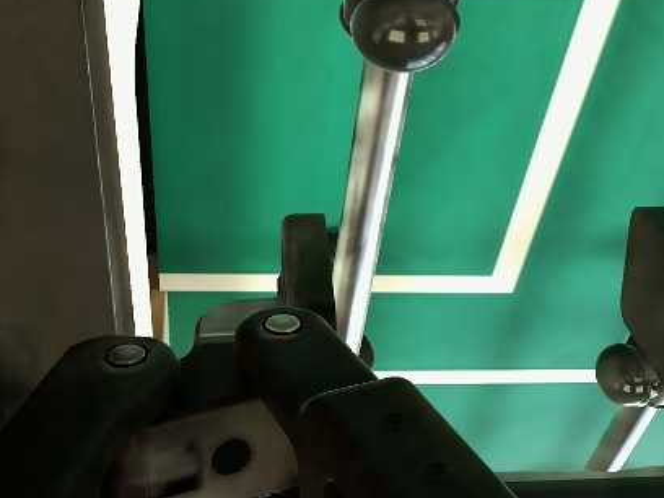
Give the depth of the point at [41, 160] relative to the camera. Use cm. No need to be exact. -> 28
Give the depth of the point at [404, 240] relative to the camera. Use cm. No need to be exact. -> 49
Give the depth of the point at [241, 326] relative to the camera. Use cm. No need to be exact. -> 12
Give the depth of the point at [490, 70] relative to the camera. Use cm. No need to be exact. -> 41
